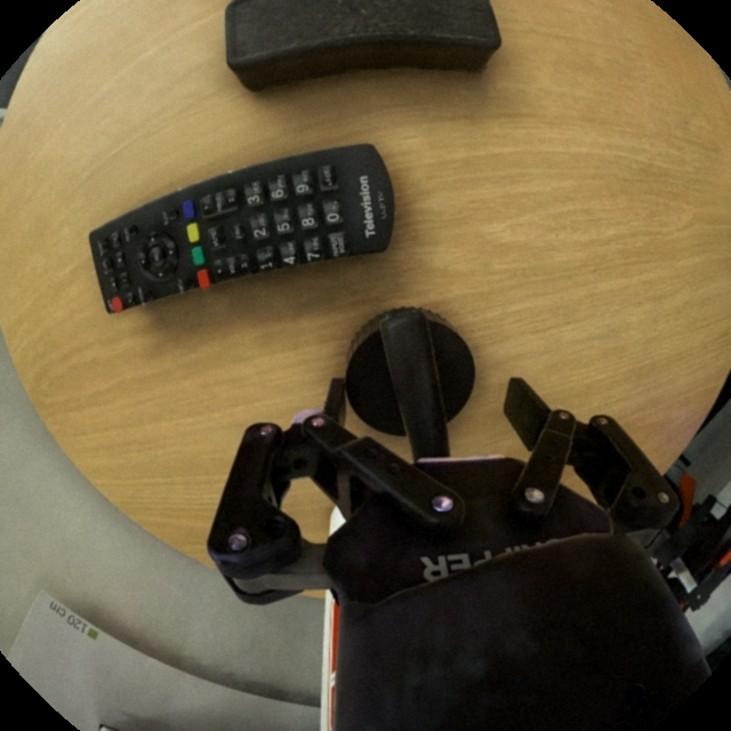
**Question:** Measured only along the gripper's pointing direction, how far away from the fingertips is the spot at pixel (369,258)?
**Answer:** 0.9 cm.

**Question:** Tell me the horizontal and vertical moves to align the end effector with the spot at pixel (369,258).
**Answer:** 3.1 cm to the left, 6.4 cm up.

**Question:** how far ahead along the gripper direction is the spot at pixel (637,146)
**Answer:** 1.3 cm.

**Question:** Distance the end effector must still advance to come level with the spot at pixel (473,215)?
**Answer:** 1.0 cm.

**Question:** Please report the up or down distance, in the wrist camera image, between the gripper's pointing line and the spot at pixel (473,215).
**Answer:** 8.9 cm up.

